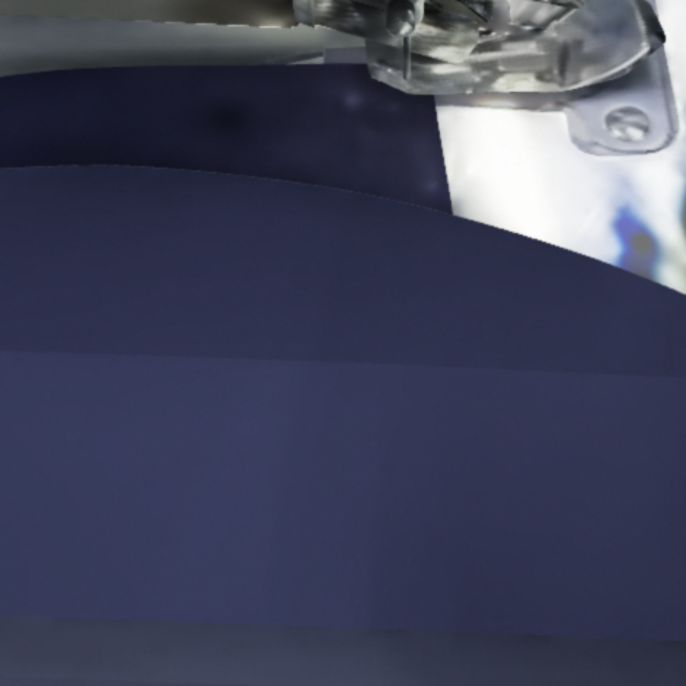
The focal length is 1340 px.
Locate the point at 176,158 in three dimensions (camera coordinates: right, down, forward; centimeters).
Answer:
(-2.8, -3.1, 22.8)

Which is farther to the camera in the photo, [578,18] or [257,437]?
[578,18]

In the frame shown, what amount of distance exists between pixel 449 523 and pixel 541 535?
0.043 ft

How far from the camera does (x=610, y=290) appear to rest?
0.687 feet

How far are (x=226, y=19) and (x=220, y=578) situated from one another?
90 mm

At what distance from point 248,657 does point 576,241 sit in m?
0.085

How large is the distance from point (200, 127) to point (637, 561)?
4.07 inches

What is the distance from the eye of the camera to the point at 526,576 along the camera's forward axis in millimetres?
189

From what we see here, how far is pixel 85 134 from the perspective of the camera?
23.1 centimetres

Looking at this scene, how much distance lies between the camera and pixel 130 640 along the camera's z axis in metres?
0.199

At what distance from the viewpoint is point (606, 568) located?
0.189 metres

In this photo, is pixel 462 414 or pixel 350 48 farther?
pixel 350 48

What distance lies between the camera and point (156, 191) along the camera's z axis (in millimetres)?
221

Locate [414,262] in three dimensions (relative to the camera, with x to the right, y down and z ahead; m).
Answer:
(0.011, -0.013, 0.212)

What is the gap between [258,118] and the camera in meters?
0.231

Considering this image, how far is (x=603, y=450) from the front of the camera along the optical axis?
19.5cm

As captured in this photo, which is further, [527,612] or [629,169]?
[629,169]

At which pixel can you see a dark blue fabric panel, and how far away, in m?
[513,526], 0.192 m
